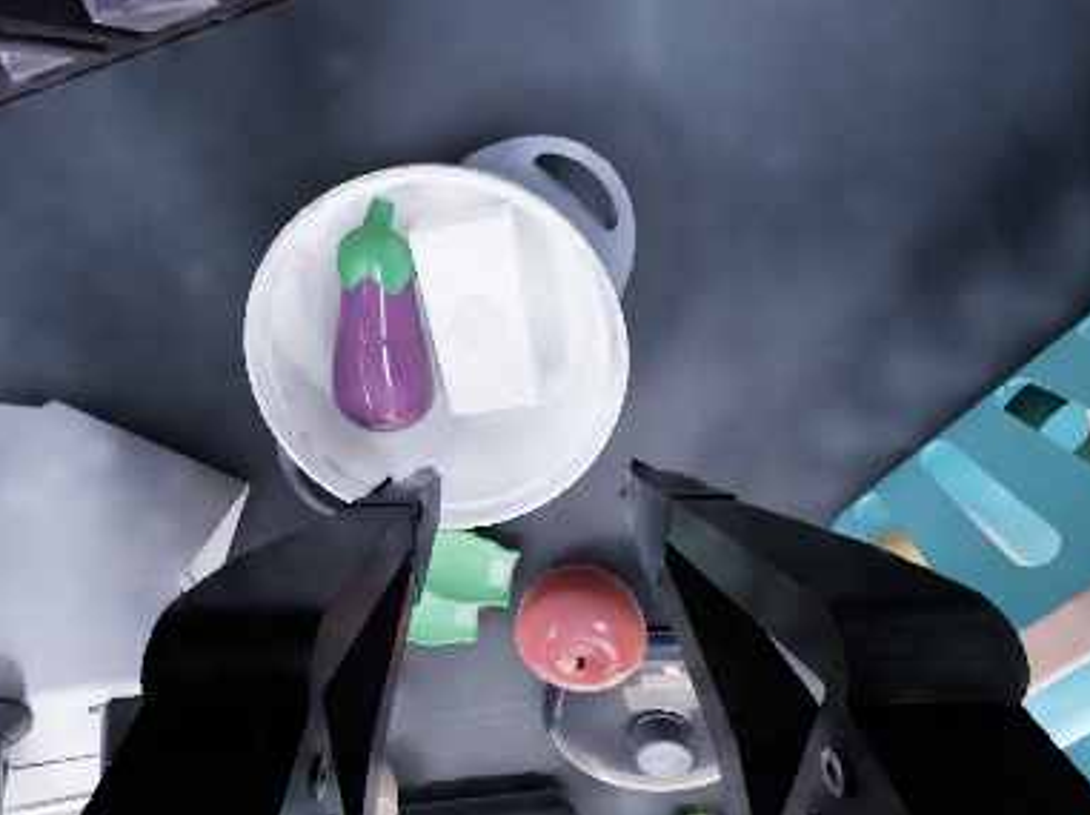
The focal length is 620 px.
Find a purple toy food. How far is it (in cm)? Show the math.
Location: (373, 313)
Edge pixels: (384, 197), (384, 434)
Size in pixels = 434 - 197 = 237 px
True size ~ 7.9 cm
Depth = focal length * true size / size in pixels = 620 * 7.9 / 237 = 20.7 cm
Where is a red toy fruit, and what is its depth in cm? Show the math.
Location: (556, 627)
Edge pixels: (515, 629), (646, 629)
Size in pixels = 646 - 515 = 131 px
True size ~ 5.4 cm
Depth = focal length * true size / size in pixels = 620 * 5.4 / 131 = 25.6 cm
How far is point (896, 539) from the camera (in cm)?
25.1
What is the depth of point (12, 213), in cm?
23.8
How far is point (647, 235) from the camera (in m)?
0.221
